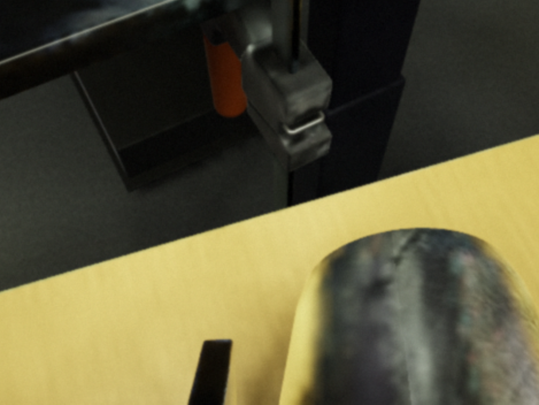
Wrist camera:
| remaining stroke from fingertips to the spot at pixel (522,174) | 6.7 centimeters |
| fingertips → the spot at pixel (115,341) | 8.9 centimeters |
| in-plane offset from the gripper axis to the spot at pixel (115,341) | Left: 8.3 centimeters / down: 1.1 centimeters |
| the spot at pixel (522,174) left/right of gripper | Right |
